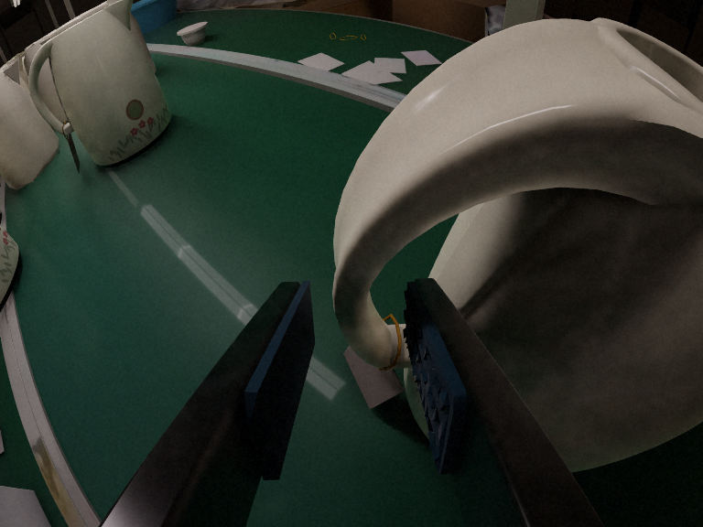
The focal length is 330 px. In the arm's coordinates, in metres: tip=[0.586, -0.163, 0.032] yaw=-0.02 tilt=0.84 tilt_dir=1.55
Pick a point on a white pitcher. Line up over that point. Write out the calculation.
White pitcher: pixel (89, 69)
Spot straight below the gripper: (360, 354)
Error right in the picture ≈ -0.307 m
Error up in the picture ≈ 0.286 m
Picture right, in the arm's axes = (cos(yaw), sin(yaw)) = (cos(-0.02), sin(-0.02)) = (1.000, -0.020)
Picture up, in the arm's axes = (-sin(yaw), cos(yaw)) = (0.020, 1.000)
Move = error right × picture right + error up × picture up = -0.307 × (1.000, -0.020) + 0.286 × (0.020, 1.000) = (-0.301, 0.292) m
Goal = tip + move = (0.586, -0.163) + (-0.301, 0.292) = (0.285, 0.129) m
Length of the move = √((-0.301)² + 0.292²) = 0.419 m
Lined up already (within 0.02 m)? 0.419 ≥ 0.02, so no
